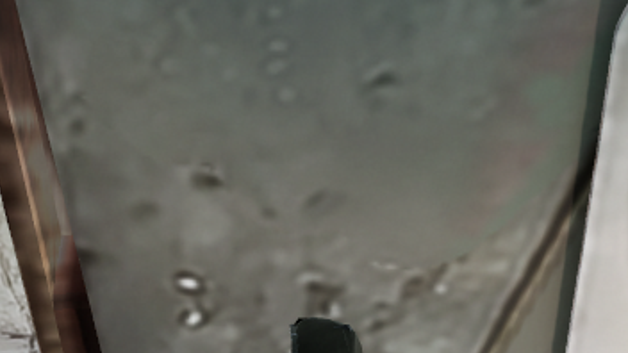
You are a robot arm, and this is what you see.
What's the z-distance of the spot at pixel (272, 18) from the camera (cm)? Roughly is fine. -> 15
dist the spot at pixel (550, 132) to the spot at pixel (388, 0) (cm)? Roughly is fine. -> 3
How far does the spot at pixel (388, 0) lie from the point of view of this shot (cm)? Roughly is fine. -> 15
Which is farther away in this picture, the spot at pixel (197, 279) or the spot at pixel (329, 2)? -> spot at pixel (197, 279)
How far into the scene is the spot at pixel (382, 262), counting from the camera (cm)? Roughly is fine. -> 19
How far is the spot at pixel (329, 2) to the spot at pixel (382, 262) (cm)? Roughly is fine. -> 5
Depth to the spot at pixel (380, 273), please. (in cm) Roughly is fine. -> 19
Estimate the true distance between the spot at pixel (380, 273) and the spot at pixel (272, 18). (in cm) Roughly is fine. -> 5
